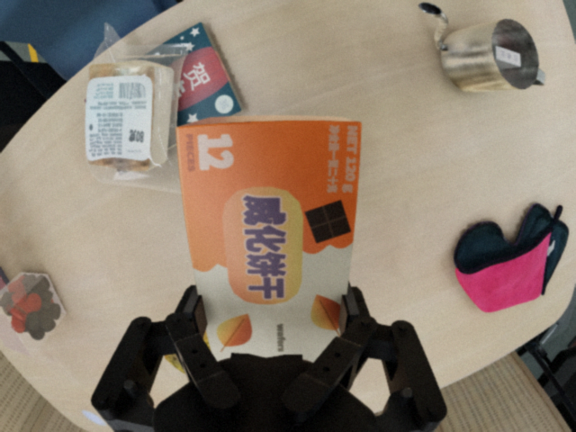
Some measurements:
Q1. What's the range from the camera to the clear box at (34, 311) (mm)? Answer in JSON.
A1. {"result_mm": 276}

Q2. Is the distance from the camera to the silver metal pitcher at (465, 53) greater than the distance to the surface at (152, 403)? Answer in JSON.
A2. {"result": true}

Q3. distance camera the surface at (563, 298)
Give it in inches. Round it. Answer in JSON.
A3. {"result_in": 14}

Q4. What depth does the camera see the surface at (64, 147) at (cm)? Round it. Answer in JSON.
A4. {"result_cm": 26}

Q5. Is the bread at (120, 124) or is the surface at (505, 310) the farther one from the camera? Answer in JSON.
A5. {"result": "surface at (505, 310)"}

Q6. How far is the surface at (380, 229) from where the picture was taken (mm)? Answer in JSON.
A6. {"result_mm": 296}

